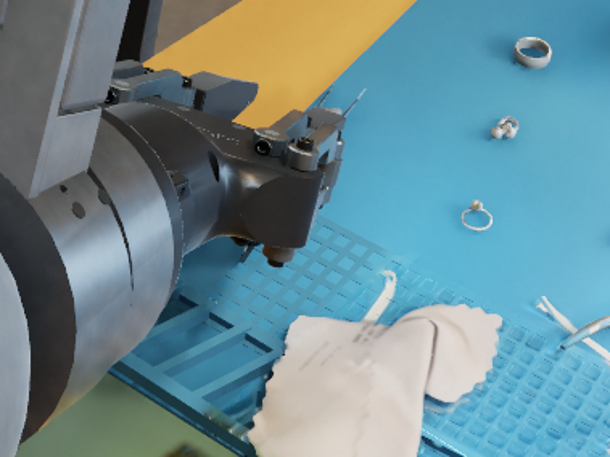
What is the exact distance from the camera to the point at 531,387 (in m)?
0.495

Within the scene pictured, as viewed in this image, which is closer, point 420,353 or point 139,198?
point 139,198

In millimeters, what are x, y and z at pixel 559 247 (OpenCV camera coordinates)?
(106, 8, 547)

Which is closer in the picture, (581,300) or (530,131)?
(581,300)

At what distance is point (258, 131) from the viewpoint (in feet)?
1.341

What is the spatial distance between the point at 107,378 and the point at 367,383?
9.6 centimetres

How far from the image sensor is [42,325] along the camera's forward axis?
0.284 metres

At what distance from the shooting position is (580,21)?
25.86 inches

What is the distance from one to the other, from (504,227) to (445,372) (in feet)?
0.285

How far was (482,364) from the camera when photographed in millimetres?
499

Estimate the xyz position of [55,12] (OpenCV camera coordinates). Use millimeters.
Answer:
(-50, -44, 268)

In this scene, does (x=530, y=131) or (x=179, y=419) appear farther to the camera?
(x=530, y=131)

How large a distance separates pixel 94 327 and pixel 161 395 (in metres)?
0.194

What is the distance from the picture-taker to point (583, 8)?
66.5 centimetres

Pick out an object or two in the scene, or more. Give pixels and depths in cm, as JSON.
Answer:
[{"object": "pale cleaning cloth", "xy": [361, 378], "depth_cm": 47.7}]

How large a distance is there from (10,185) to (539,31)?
421 millimetres

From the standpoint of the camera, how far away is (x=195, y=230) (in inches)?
14.82

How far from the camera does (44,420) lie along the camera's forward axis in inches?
11.41
